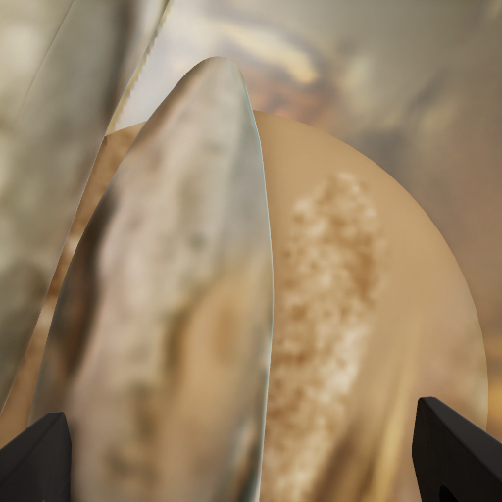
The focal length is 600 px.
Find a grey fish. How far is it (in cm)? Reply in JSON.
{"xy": [142, 424], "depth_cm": 10.7}
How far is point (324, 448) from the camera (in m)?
0.124
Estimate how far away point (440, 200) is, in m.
0.129
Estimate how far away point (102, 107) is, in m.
0.113
